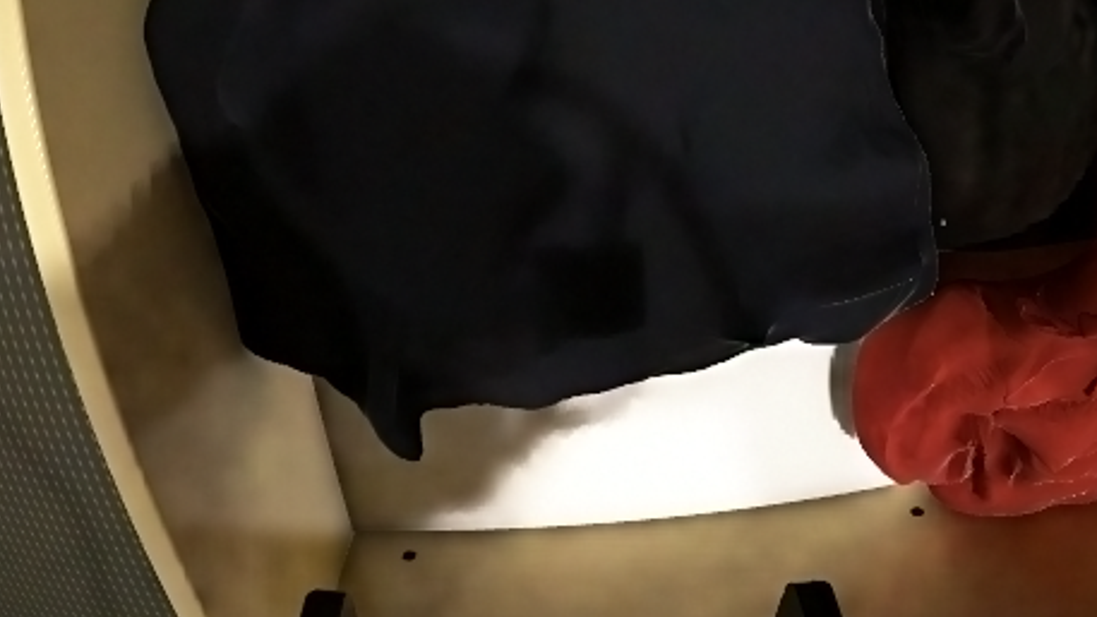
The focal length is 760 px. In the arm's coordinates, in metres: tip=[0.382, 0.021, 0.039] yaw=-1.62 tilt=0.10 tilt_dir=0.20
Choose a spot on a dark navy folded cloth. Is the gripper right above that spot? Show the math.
Dark navy folded cloth: at (534, 169)
Spot straight below the gripper: (562, 301)
Gap right in the image ≈ -0.008 m
Gap up in the image ≈ 0.044 m
Image right, in the arm's axes = (cos(yaw), sin(yaw)) = (cos(-1.62), sin(-1.62)) = (-0.049, -0.999)
Image up, in the arm's axes = (-sin(yaw), cos(yaw)) = (0.999, -0.049)
Move = gap right · image right + gap up · image up = -0.008 · (-0.049, -0.999) + 0.044 · (0.999, -0.049) = (0.044, 0.006) m
New position = tip + move = (0.382, 0.021) + (0.044, 0.006) = (0.426, 0.027) m
Length of the move = √(0.044² + 0.006²) = 0.044 m
Lined up (within 0.02 m)? 0.044 ≥ 0.02, so no
